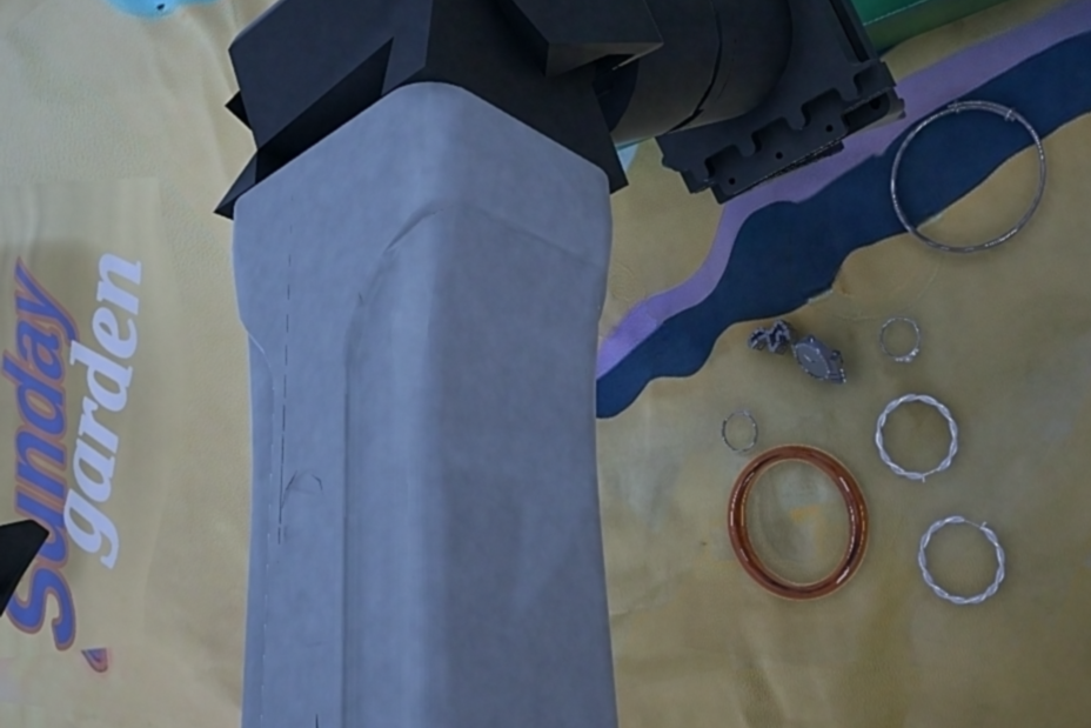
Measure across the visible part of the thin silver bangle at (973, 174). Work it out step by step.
Physical size ≈ 6.9 cm
Opposite edges: (901, 222), (1036, 133)
Size in pixels = sqrt((1036 - 901)^2 + (222 - 133)^2) = 162 px
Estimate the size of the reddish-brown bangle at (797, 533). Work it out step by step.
Physical size ≈ 7.5 cm
Opposite edges: (797, 444), (797, 600)
Size in pixels = 600 - 444 = 156 px
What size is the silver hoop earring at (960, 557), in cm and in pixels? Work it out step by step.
Physical size ≈ 3.8 cm
Opposite edges: (941, 519), (981, 600)
Size in pixels = sqrt((981 - 941)^2 + (600 - 519)^2) = 90 px
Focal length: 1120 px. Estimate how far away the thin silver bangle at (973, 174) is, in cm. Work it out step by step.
Depth = focal length * physical size / size in pixels = 1120 * 6.9 / 162 = 47.7 cm
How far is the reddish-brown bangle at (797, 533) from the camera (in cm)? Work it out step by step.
Depth = focal length * physical size / size in pixels = 1120 * 7.5 / 156 = 53.8 cm
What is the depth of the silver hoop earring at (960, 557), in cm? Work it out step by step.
Depth = focal length * physical size / size in pixels = 1120 * 3.8 / 90 = 47.3 cm
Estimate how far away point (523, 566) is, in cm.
18.7
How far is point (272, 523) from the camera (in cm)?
19.0
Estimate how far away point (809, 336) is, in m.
0.524
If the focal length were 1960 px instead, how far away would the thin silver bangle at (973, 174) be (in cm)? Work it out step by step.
Depth = focal length * physical size / size in pixels = 1960 * 6.9 / 162 = 83.5 cm
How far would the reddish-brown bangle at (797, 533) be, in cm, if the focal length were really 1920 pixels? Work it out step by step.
Depth = focal length * physical size / size in pixels = 1920 * 7.5 / 156 = 92.3 cm
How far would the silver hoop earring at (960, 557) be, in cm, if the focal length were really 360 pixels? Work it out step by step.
Depth = focal length * physical size / size in pixels = 360 * 3.8 / 90 = 15.2 cm
